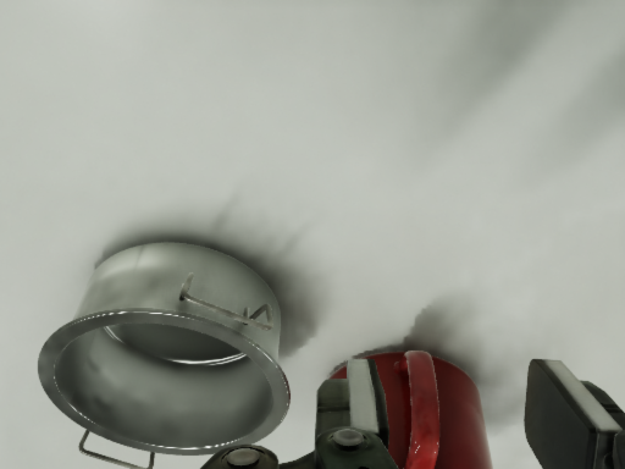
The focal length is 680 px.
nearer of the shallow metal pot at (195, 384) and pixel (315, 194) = pixel (315, 194)
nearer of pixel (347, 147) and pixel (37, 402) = pixel (347, 147)
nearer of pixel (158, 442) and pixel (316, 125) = pixel (316, 125)
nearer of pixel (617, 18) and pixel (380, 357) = pixel (617, 18)
